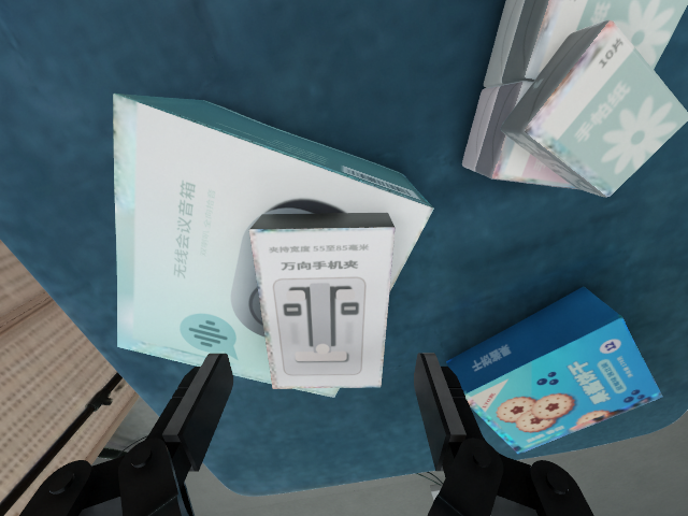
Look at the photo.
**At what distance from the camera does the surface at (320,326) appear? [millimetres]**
157 millimetres from the camera.

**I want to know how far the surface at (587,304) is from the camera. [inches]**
Close to 10.5 inches.

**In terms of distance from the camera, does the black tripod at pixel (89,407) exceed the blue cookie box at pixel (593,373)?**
yes

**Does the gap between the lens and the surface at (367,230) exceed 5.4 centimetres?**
yes

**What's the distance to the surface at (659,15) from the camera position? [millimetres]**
About 143 millimetres.

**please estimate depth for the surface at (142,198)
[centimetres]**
Estimated at 14.7 centimetres.

